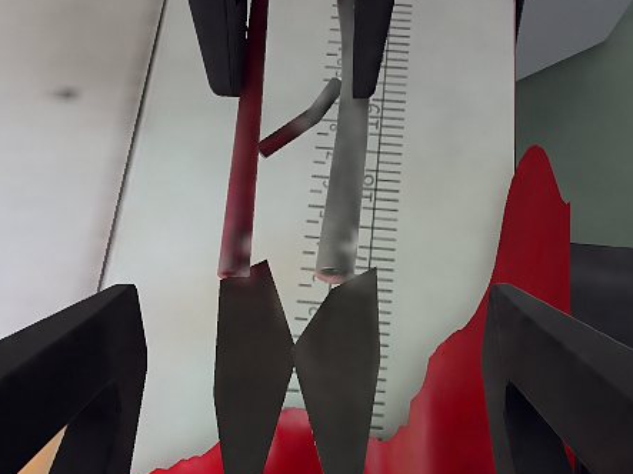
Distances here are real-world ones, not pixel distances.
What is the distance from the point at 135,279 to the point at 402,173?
8.4 cm

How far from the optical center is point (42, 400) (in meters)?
0.072

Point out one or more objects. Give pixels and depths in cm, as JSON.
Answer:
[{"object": "thread snips", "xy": [352, 340], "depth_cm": 11.0}]

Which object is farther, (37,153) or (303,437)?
(37,153)

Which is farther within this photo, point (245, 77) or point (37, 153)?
point (37, 153)

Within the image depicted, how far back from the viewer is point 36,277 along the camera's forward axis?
211 mm

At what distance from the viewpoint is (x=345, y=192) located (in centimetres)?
11.6

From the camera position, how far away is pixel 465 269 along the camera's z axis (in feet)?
0.689

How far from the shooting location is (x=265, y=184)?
8.78 inches

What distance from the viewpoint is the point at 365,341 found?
11.0cm

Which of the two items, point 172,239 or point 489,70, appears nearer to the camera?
point 172,239

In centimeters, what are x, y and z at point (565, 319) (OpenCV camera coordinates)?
(2.8, 0.9, 8.4)

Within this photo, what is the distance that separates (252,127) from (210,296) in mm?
95

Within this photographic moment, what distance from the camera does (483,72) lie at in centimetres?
23.8

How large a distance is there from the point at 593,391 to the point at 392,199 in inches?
6.15

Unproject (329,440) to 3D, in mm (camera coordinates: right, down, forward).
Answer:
(2, 29, 104)

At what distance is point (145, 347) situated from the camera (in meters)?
0.109

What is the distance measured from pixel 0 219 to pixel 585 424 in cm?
19.2
